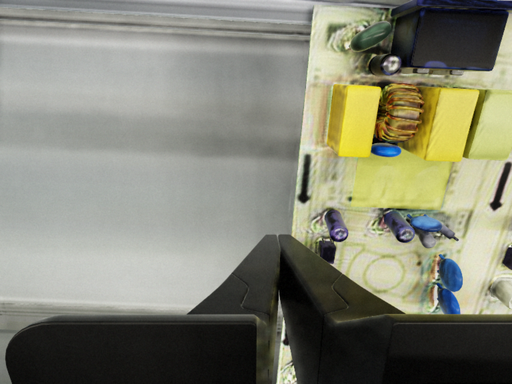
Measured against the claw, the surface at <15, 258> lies left.
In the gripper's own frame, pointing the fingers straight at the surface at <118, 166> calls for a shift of 7.4cm to the left and 1.5cm up.
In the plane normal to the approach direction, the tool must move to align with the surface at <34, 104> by 10.8cm to the left and 4.4cm up.
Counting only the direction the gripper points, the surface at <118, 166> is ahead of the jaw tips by 5.4cm.
